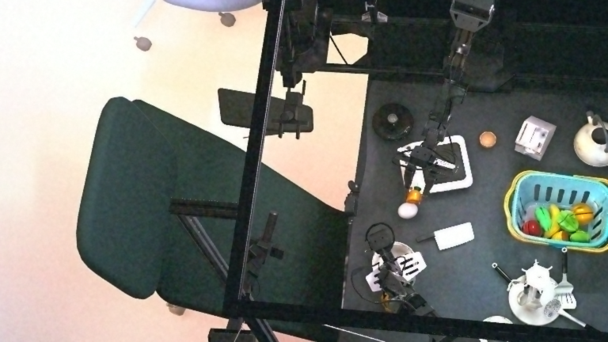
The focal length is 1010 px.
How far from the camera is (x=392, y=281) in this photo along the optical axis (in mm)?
2344

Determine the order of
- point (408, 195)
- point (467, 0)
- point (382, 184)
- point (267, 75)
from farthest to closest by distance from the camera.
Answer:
point (382, 184)
point (408, 195)
point (467, 0)
point (267, 75)

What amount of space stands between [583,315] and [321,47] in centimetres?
104.9

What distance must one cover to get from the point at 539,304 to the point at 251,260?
735 millimetres

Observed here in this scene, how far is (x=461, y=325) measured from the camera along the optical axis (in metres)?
1.31

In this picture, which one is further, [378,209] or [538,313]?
[378,209]

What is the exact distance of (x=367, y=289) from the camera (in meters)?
2.67

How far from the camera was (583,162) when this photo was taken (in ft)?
8.95

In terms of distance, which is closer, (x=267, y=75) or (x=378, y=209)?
(x=267, y=75)

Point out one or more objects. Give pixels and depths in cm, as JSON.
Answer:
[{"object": "toy cleaver", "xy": [456, 231], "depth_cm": 269.6}, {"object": "toy slotted turner", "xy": [567, 286], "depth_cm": 257.1}, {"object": "toy knife block", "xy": [541, 134], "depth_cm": 264.3}, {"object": "toy lid", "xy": [398, 125], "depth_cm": 282.1}]

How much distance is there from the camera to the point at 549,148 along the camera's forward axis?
2.76 meters

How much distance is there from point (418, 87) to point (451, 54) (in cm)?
39.4

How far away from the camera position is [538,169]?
274.1 centimetres

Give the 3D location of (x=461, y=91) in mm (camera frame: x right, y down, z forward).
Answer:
(391, -197, 2497)

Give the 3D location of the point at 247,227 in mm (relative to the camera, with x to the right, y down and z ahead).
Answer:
(-78, 78, 1398)

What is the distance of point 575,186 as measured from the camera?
2.61 m

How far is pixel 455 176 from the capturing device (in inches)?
107.36

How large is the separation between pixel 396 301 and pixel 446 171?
41.8cm
